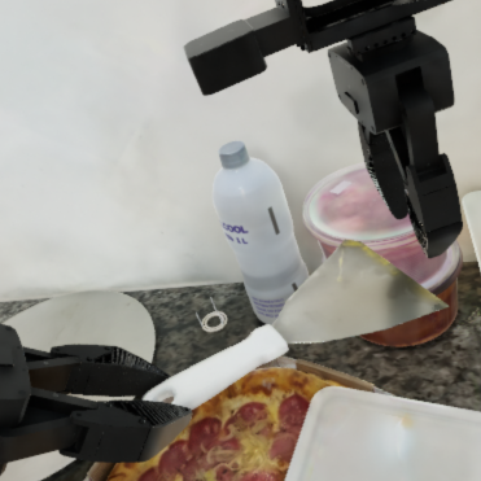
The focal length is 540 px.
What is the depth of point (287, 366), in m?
0.60
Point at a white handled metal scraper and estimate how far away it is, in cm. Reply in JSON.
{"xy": [368, 285], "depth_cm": 44.7}
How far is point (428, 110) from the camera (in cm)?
34.2
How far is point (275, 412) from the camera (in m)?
0.56
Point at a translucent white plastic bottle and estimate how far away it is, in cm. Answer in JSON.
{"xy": [257, 241], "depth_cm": 61.0}
